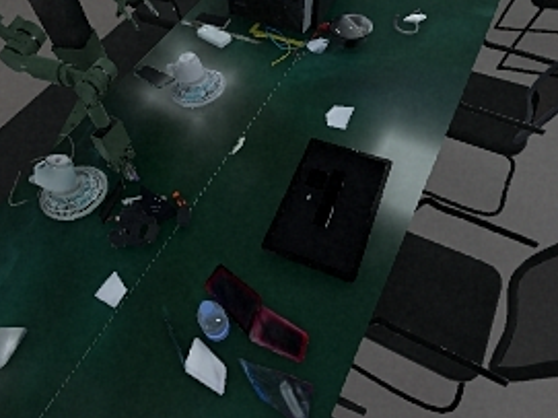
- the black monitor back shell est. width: 246 millimetres
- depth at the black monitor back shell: 1146 millimetres
